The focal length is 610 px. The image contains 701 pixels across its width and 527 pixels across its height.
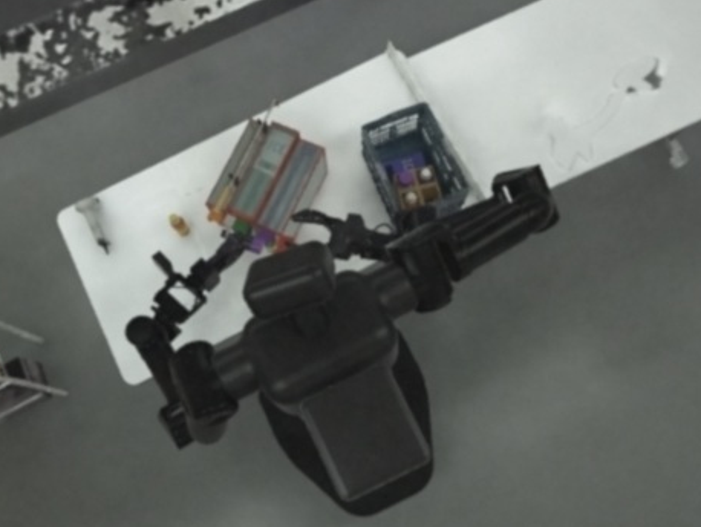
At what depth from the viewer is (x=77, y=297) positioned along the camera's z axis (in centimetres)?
254.7

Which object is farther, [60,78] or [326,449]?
[60,78]

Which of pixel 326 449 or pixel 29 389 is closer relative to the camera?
pixel 326 449

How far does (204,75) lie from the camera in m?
2.852

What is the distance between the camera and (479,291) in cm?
252.9

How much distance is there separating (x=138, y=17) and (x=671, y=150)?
2.484m

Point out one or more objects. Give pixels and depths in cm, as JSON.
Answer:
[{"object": "scanner", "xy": [97, 229], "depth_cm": 177.5}, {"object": "dark basket", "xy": [383, 153], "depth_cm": 188.0}]

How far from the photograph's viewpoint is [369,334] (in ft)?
3.382

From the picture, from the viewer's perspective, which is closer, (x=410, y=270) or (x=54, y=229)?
(x=410, y=270)

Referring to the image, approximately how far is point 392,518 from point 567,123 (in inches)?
60.43

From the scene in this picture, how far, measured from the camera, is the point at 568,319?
2.489 metres

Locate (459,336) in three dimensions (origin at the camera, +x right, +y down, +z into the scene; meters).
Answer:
(0.446, 0.298, 2.475)

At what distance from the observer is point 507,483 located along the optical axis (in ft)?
7.562

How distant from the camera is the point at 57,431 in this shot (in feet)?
7.821

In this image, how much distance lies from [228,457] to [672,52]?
6.905 feet

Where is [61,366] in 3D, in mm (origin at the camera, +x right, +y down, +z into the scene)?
(-1205, 431, 2461)

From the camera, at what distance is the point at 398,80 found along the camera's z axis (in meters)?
1.958

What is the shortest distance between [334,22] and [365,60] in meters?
0.252
